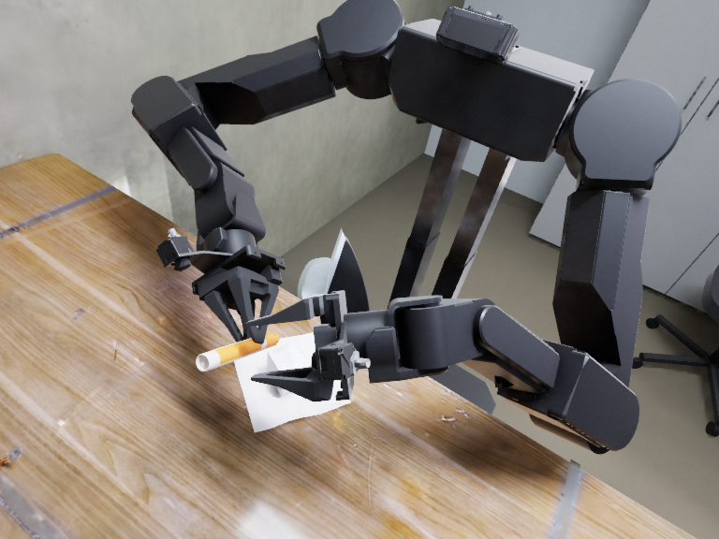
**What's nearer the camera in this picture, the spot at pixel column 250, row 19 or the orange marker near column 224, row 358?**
orange marker near column 224, row 358

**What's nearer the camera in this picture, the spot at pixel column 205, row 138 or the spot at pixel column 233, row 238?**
spot at pixel column 233, row 238

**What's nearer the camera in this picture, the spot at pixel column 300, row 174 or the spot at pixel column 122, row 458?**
spot at pixel column 122, row 458

